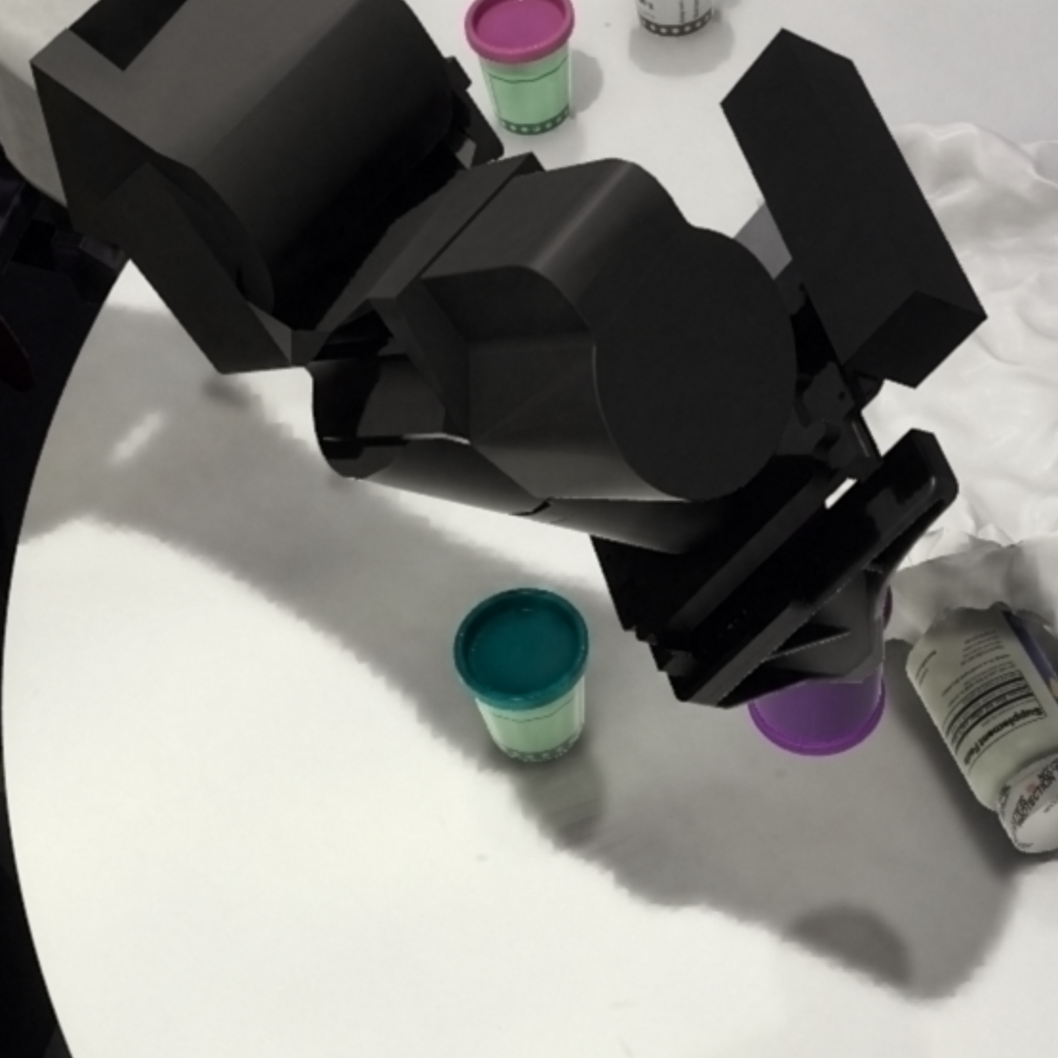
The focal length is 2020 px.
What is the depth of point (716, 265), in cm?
42.5
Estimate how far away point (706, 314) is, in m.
0.425
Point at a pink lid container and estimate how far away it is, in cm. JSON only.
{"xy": [529, 92], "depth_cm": 93.5}
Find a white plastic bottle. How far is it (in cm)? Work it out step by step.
Pixel: (975, 687)
Edge pixels: (942, 732), (1053, 670)
Apparent size = √((1053 − 942)² + (732 − 670)²) = 127 px
True size ≈ 4.6 cm
Distance = focal length × true size / apparent size = 2020 × 4.6 / 127 = 73.2 cm
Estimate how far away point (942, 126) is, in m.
0.866
